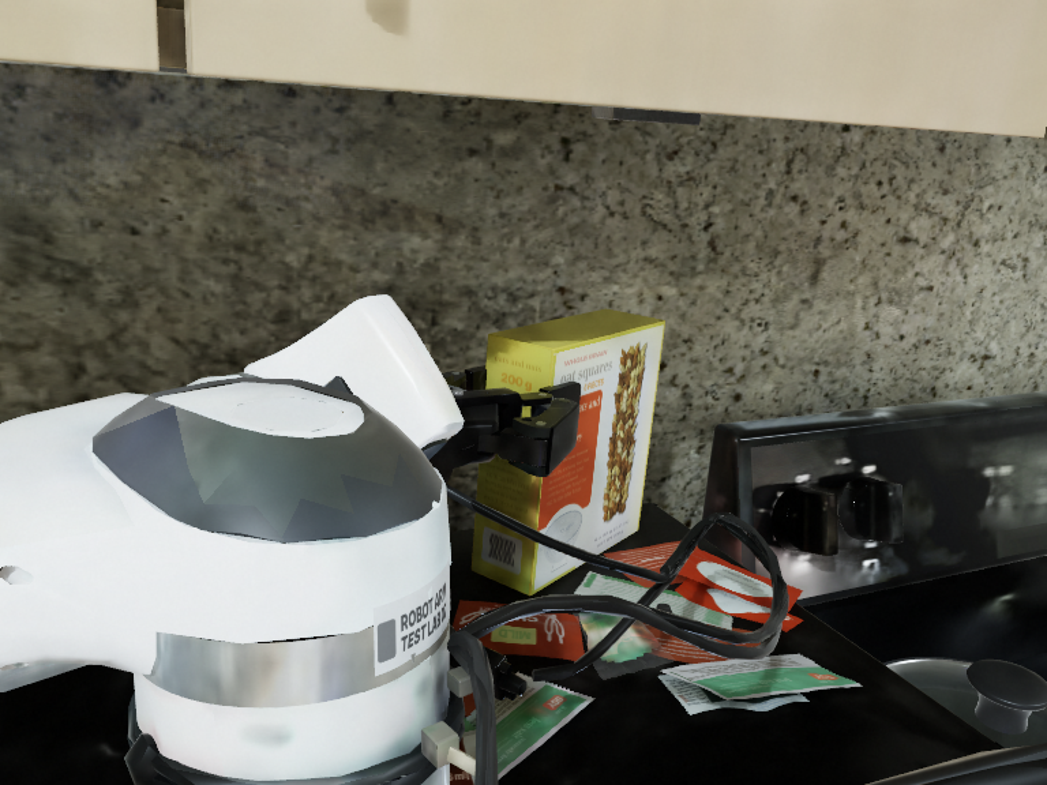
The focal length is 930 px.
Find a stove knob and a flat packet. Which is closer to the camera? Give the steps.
Stove knob: pixel (879, 509), depth ≈ 74.8 cm
Flat packet: pixel (780, 672), depth ≈ 49.2 cm
Compare the depths: 49.2 < 74.8
Closer to the camera: flat packet
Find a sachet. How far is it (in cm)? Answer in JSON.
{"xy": [693, 701], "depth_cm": 47.4}
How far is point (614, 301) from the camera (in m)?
0.727
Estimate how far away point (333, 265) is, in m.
0.627
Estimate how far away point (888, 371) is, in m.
0.876
